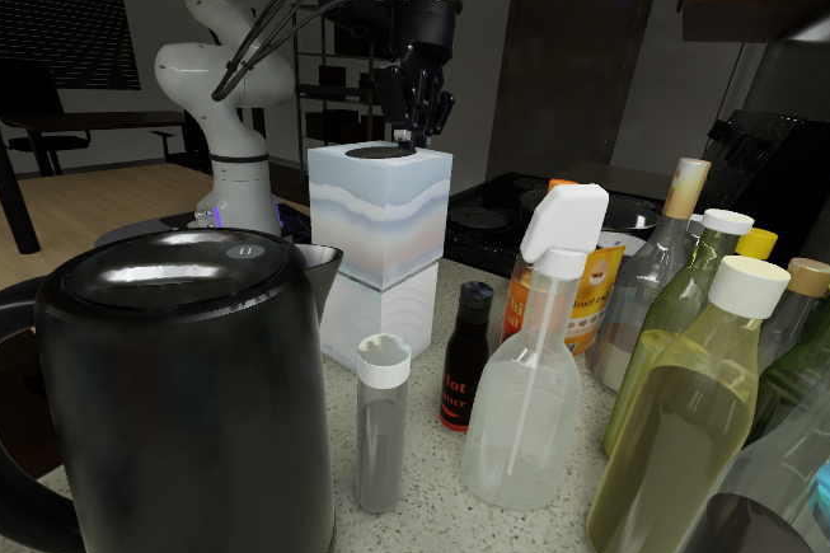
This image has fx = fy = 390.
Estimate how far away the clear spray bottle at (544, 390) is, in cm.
29.8
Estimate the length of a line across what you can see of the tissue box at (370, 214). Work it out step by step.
True size ≈ 15.9 cm
Edge pixels: (310, 214), (447, 214)
Size in pixels = 447 − 310 = 137 px
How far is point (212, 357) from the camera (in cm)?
17.3
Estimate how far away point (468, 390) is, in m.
0.392
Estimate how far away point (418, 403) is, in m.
0.449
